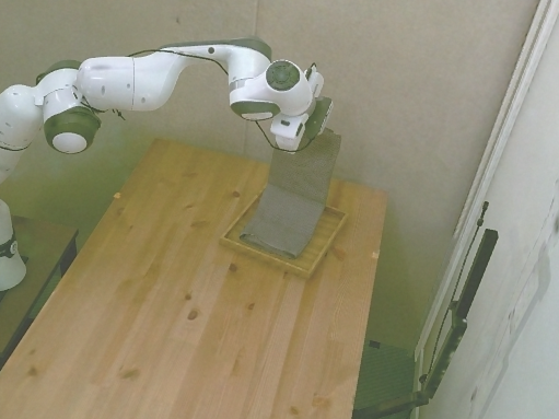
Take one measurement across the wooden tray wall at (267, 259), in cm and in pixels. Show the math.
True size ≈ 25.2 cm
Edge pixels: (222, 241), (310, 276)
Size in pixels = sqrt((310 - 222)^2 + (276 - 241)^2) = 95 px
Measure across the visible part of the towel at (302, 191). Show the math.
True size ≈ 17.4 cm
Edge pixels: (268, 178), (325, 201)
Size in pixels = sqrt((325 - 268)^2 + (201 - 178)^2) = 61 px
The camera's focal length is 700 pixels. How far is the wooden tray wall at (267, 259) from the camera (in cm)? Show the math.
Distance = focal length * true size / size in pixels = 700 * 25.2 / 95 = 185.7 cm
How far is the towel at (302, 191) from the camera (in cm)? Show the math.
Distance = focal length * true size / size in pixels = 700 * 17.4 / 61 = 199.7 cm
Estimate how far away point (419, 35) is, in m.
1.846
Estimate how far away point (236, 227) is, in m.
1.907
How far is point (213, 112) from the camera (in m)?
2.122
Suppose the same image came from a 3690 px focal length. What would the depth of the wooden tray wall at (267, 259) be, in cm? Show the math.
Distance = focal length * true size / size in pixels = 3690 * 25.2 / 95 = 978.8 cm
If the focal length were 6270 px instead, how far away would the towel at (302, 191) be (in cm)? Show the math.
Distance = focal length * true size / size in pixels = 6270 * 17.4 / 61 = 1788.5 cm
